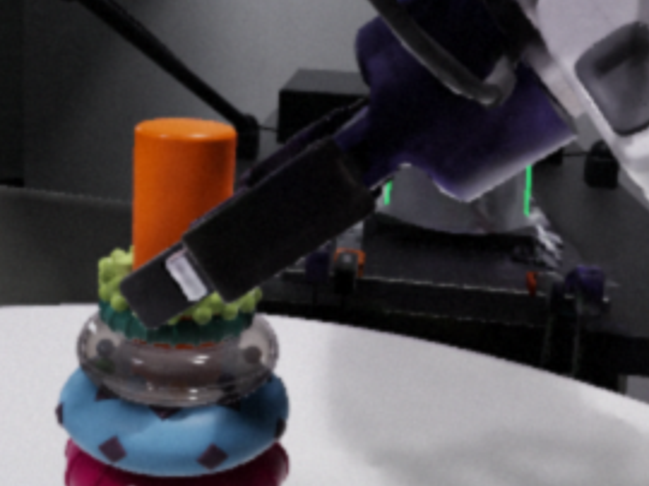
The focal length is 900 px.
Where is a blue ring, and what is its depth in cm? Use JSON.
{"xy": [167, 441], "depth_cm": 33.5}
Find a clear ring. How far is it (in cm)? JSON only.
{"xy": [179, 374], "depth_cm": 33.6}
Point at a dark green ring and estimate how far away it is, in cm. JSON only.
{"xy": [121, 323], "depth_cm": 35.0}
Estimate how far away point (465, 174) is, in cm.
30.3
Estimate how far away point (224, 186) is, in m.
0.352
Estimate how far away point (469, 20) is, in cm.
28.9
